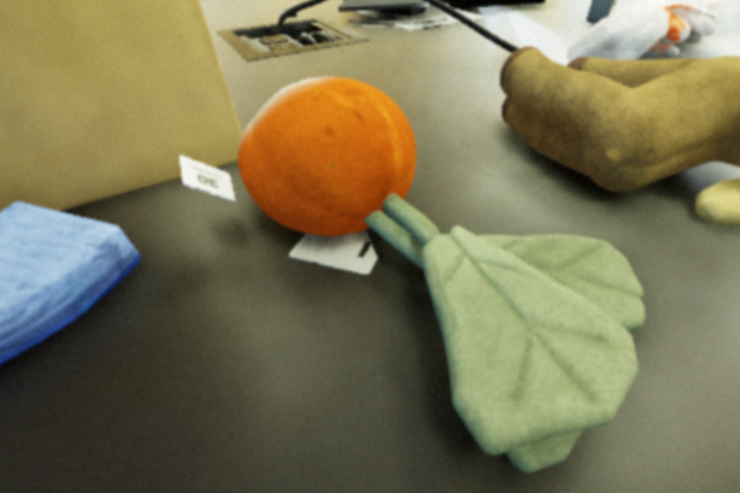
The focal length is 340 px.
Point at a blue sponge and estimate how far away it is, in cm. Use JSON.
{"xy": [16, 293], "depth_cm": 12.7}
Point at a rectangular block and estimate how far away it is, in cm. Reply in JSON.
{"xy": [601, 4], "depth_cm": 47.7}
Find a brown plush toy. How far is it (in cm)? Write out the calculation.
Pixel: (587, 124)
Edges: (719, 225), (726, 55)
Span in the image = sqrt((726 - 719)**2 + (225 - 55)**2) = 170 px
Actual span ~ 8.9 cm
Distance = focal length * actual span / span in the image = 340 * 8.9 / 170 = 17.8 cm
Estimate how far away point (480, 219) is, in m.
0.19
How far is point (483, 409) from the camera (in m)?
0.08
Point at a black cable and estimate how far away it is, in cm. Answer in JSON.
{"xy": [309, 4], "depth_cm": 45.8}
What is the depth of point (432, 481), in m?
0.10
